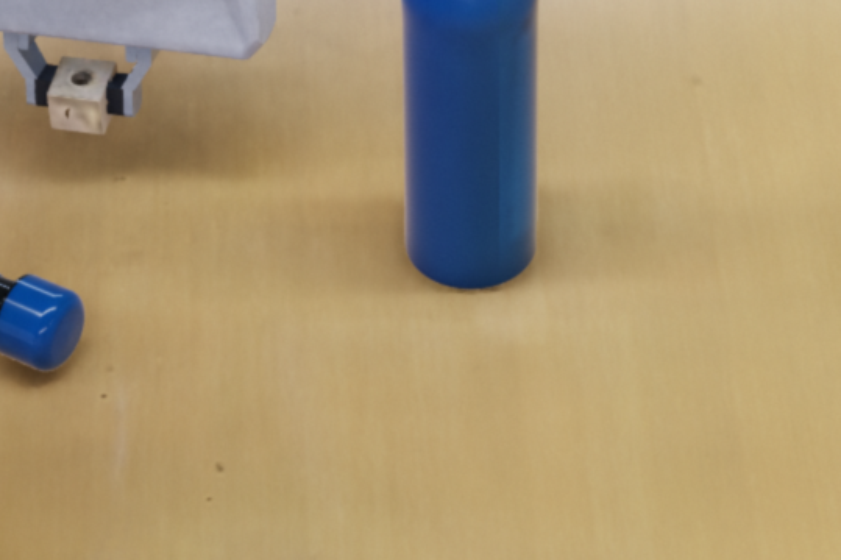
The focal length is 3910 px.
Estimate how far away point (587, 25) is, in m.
2.16
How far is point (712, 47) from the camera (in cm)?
213.9
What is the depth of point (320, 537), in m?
1.88
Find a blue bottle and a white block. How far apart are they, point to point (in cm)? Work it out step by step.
Blue bottle: pixel (482, 94), depth ≈ 191.2 cm
White block: pixel (80, 81), depth ≈ 205.0 cm
Offset in the image plane ≈ 20.6 cm
Depth offset = 205.0 - 191.2 = 13.8 cm
Distance = √(offset in the image plane² + depth offset²) = √(20.6² + 13.8²) = 24.8 cm
